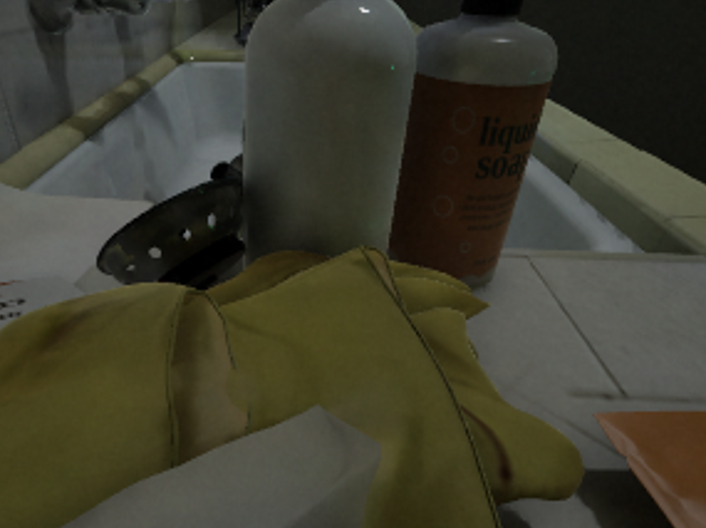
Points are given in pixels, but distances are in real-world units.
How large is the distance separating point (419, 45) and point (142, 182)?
1.648 ft

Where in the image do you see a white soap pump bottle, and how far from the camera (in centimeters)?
[298,45], 16.7 centimeters

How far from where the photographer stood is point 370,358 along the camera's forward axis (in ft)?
0.44

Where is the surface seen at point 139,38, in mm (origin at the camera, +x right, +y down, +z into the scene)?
(-349, -364, 696)

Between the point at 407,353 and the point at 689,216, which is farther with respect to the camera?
the point at 689,216

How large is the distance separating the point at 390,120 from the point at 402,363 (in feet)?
0.33

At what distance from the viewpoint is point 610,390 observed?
0.21 metres

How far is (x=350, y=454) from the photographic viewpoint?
11.2cm

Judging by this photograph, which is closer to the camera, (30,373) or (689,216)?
(30,373)

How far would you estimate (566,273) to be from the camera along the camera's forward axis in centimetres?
28.8

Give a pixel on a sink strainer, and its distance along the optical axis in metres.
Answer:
(216, 249), 0.192 metres

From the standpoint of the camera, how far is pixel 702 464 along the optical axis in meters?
0.16

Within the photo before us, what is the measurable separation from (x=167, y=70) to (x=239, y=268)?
67.5cm

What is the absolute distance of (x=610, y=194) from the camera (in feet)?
1.34

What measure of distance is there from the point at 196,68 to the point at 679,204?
31.79 inches

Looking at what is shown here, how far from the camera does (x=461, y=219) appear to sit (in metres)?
0.24

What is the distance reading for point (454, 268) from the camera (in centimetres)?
25.0

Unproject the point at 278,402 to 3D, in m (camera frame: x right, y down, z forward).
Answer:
(-0.022, 0.038, 0.125)

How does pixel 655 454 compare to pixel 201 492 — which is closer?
pixel 201 492
